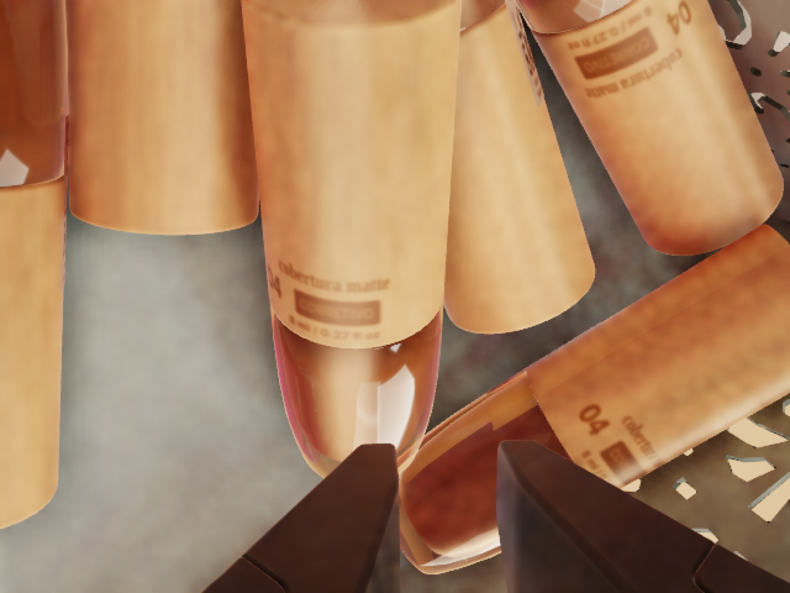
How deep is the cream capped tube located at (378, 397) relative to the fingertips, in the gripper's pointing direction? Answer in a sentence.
The forward distance from the fingertips along the gripper's pointing direction to the cream capped tube located at (378, 397) is 1.4 inches.
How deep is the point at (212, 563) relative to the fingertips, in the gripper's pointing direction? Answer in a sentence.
The forward distance from the fingertips along the gripper's pointing direction to the point at (212, 563) is 2.4 inches.
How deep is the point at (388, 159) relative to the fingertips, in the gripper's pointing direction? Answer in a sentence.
The forward distance from the fingertips along the gripper's pointing direction to the point at (388, 159) is 0.8 inches.
